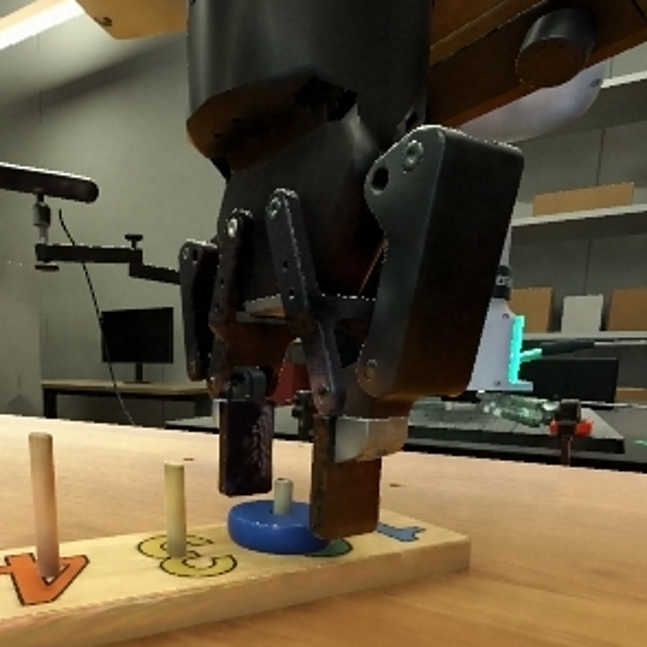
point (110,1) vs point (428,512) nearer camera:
Point (110,1)
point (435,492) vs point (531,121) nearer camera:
Point (435,492)
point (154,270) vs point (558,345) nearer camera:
Point (558,345)
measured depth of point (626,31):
218 millimetres
